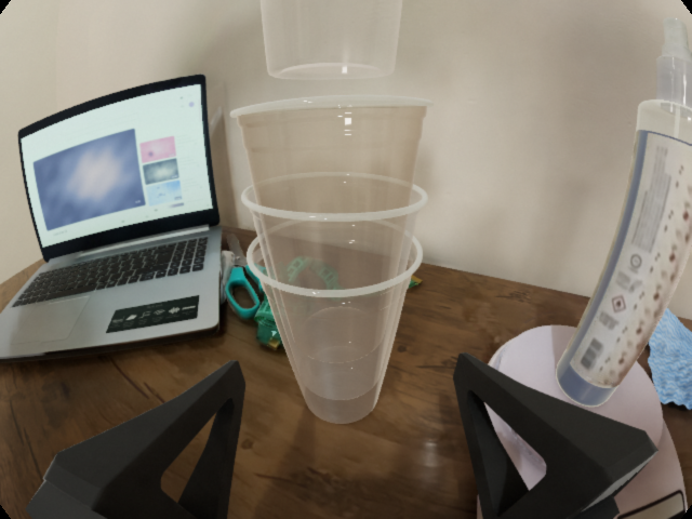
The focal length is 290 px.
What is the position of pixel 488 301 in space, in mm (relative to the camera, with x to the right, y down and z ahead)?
(148, 43, 278)

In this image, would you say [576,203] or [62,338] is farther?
[576,203]

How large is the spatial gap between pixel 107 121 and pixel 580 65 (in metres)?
0.613

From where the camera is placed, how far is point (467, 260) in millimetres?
346

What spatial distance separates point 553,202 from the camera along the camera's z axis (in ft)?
0.883

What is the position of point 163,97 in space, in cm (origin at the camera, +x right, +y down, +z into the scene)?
(-26.6, -23.6, 32.3)

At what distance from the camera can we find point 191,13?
0.330m

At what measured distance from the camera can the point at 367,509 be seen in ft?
0.375

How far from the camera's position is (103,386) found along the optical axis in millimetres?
166

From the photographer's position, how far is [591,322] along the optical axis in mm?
116

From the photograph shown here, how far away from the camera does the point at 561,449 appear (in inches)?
1.62

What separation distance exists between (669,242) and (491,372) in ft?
0.348

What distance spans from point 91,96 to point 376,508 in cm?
111.6

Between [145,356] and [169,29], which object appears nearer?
[145,356]

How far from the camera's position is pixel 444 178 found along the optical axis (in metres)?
0.315

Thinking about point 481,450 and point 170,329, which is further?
point 170,329

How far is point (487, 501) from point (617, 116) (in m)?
0.363
